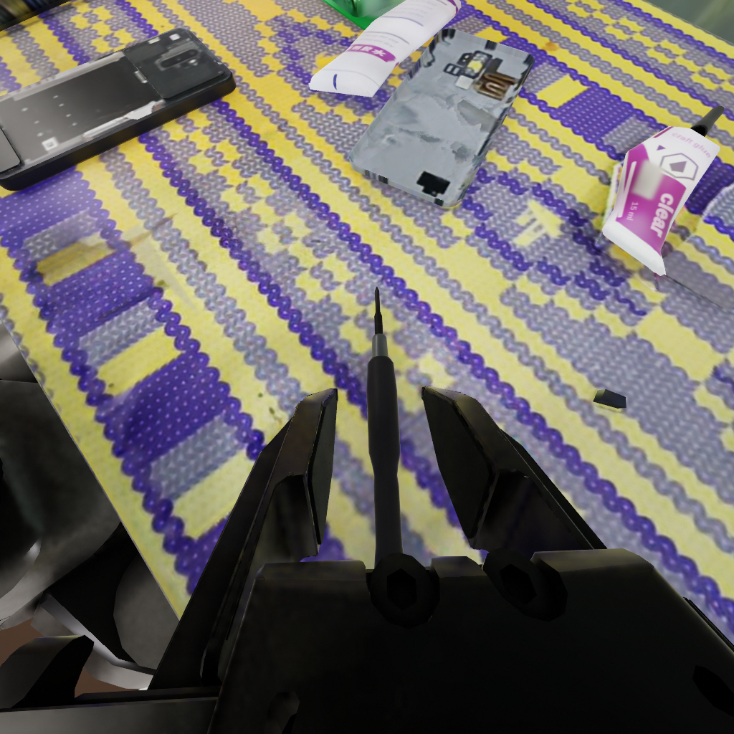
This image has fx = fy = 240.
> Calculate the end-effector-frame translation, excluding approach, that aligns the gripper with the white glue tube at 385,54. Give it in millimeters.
Right 12 mm, then up 169 mm.
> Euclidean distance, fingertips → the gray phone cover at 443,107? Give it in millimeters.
207 mm.
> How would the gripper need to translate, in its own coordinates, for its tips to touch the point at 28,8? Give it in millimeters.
Left 257 mm, then up 218 mm, then forward 211 mm.
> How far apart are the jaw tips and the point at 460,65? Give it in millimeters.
256 mm.
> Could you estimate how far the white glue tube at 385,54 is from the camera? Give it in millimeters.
161 mm.
